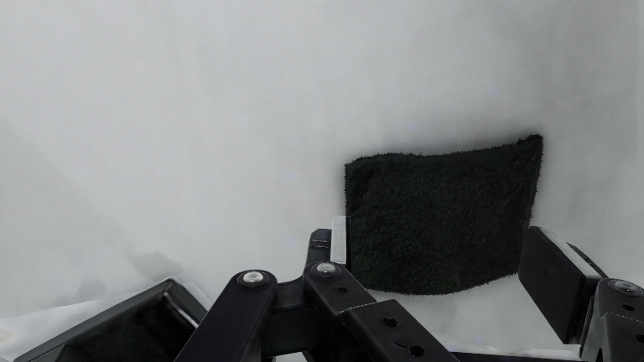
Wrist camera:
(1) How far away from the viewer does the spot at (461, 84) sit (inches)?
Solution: That's 11.9 in.
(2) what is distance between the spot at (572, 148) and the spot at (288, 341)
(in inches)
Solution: Around 11.7 in, point to point.
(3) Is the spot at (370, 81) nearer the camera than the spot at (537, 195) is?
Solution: yes
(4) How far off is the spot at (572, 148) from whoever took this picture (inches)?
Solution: The spot at (572, 148) sits about 12.9 in away.
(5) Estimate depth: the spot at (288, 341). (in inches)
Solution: About 4.5 in.
